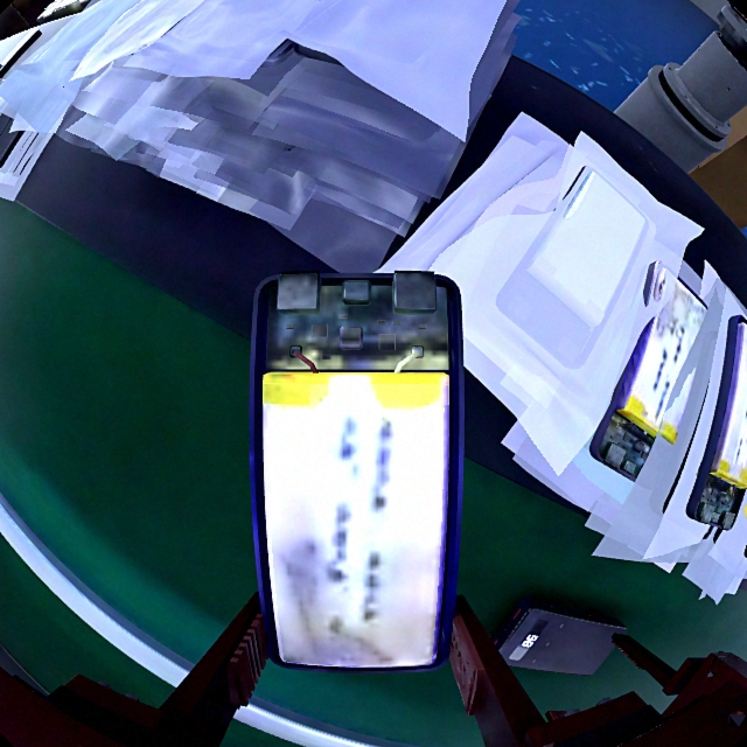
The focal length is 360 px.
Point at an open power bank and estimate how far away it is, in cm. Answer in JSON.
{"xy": [369, 448], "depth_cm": 10.0}
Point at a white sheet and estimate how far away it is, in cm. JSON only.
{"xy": [531, 330], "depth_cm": 17.8}
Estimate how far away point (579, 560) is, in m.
0.242
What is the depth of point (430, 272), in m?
0.106
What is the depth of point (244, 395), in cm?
24.6
